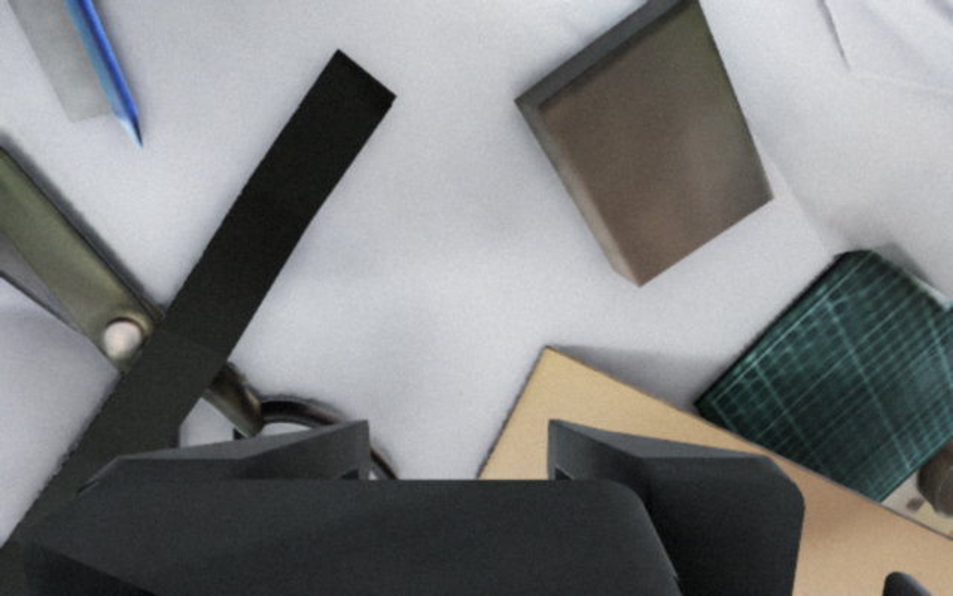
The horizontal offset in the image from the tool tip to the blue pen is 102 mm left.
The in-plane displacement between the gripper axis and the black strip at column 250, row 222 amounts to 71 mm left and 50 mm up.
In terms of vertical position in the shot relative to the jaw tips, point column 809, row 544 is further down.
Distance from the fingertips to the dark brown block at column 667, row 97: 146 mm.
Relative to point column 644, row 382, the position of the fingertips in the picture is lower.
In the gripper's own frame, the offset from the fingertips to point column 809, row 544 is 147 mm right, 91 mm down and 84 mm forward.
